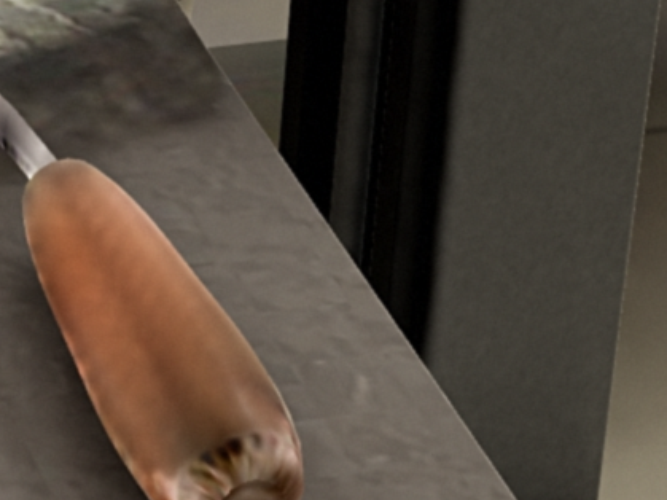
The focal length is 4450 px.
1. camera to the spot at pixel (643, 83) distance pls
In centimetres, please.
174 centimeters
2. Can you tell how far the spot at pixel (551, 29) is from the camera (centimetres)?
170 centimeters
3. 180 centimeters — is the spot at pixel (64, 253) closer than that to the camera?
yes
